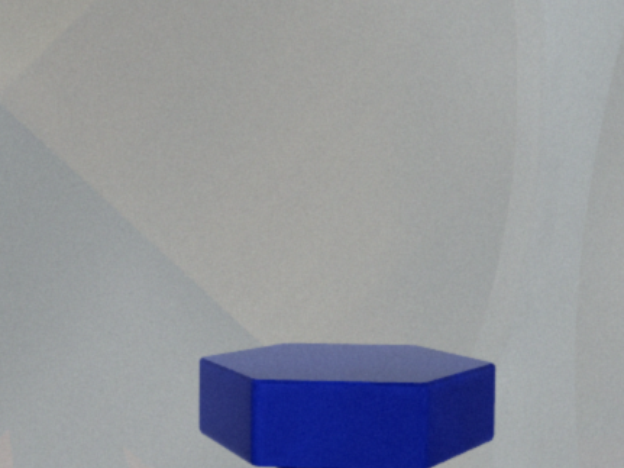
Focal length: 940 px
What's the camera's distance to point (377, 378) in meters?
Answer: 0.137 m
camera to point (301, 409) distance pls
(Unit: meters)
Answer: 0.135 m
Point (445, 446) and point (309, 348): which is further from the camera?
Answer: point (309, 348)
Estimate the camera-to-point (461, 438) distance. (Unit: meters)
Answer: 0.143 m
